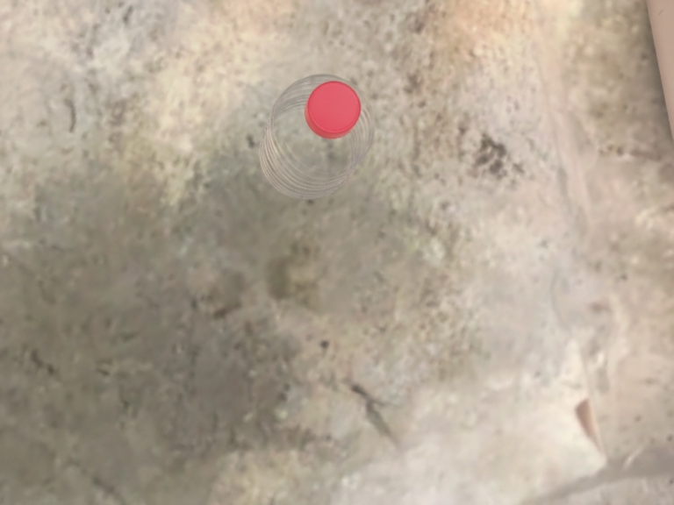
does the point at [631, 478] exceed 2.3 m in distance from the camera
Options: No | Yes
Answer: No
How far off is the point at [353, 222] from the point at [159, 175]?
Options: 0.13 m | 0.04 m | 0.07 m | 0.02 m
Answer: 0.13 m
distance from camera to the point at [159, 175]?
Options: 3.72 m | 2.06 m | 1.14 m
Answer: 1.14 m
does the point at [353, 222] sit further than 2.5 m away from the lens
Options: Yes | No
Answer: No
what depth is the point at [307, 389] at
Options: 1.14 m | 0.60 m
Answer: 1.14 m
